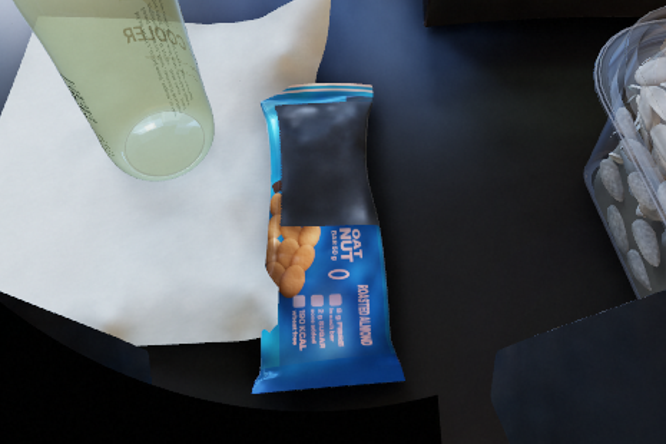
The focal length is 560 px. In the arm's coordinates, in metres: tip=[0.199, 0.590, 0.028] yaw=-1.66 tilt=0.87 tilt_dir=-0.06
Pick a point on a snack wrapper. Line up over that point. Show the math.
Snack wrapper: pixel (314, 292)
Spot straight below the gripper: (325, 431)
Error right in the picture ≈ -0.003 m
Error up in the picture ≈ 0.044 m
Picture right, in the arm's axes = (cos(yaw), sin(yaw)) = (cos(-1.66), sin(-1.66)) = (-0.089, -0.996)
Picture up, in the arm's axes = (-sin(yaw), cos(yaw)) = (0.996, -0.089)
Move = error right × picture right + error up × picture up = -0.003 × (-0.089, -0.996) + 0.044 × (0.996, -0.089) = (0.044, -0.001) m
Goal = tip + move = (0.199, 0.590) + (0.044, -0.001) = (0.243, 0.589) m
Length of the move = √(0.044² + (-0.001)²) = 0.044 m
Lined up already (within 0.02 m)? 0.044 ≥ 0.02, so no
